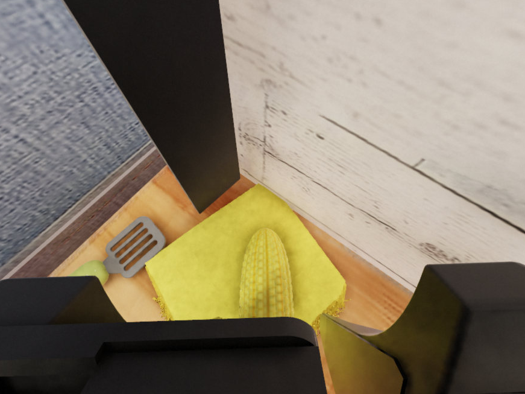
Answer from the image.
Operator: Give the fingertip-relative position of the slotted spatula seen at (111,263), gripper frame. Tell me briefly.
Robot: Approximately 4 inches left, 0 inches up and 2 inches forward.
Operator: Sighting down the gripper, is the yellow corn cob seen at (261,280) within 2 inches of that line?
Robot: yes
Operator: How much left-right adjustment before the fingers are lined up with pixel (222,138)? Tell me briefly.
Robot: 1 inch left to line up with pixel (222,138).
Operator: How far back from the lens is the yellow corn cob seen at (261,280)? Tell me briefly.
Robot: Looks like 6 inches.
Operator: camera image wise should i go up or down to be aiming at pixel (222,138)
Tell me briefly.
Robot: Camera frame says up.
